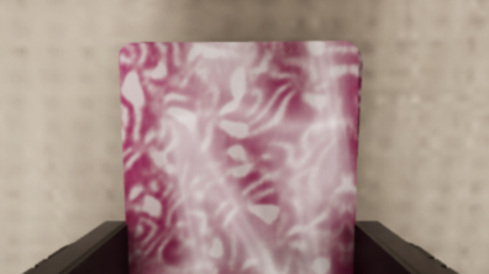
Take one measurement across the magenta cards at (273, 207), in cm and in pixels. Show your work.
True span ≈ 5.7 cm
Edges: (124, 207), (355, 207)
Span in the image = 355 - 124 = 231 px
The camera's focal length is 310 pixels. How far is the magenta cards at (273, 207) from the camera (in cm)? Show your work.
Distance from the camera = focal length × true span / span in the image = 310 × 5.7 / 231 = 7.6 cm
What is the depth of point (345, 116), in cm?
7.5
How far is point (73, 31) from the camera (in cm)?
10.0
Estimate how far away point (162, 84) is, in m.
0.074
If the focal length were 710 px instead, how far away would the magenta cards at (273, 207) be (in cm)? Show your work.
Distance from the camera = focal length × true span / span in the image = 710 × 5.7 / 231 = 17.5 cm
